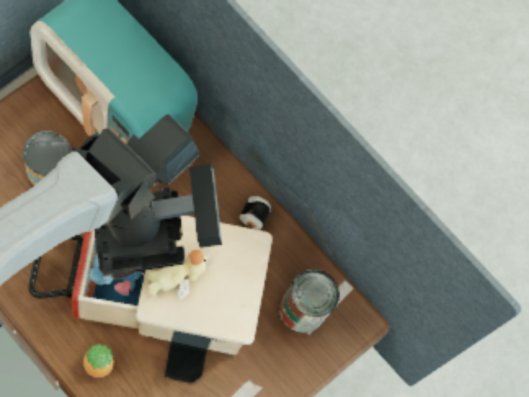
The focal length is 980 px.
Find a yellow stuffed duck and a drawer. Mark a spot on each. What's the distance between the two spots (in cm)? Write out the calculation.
Yellow stuffed duck: at (191, 263), depth ≈ 119.6 cm
Drawer: at (80, 276), depth ≈ 122.7 cm
Difference in the image plane ≈ 13.8 cm
Depth difference = 122.7 - 119.6 = 3.1 cm
Total distance = sqrt(difference in the image plane^2 + depth difference^2) = sqrt(13.8^2 + 3.1^2) = 14.1 cm
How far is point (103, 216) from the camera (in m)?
0.96
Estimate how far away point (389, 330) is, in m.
1.34
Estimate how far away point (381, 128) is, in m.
2.13
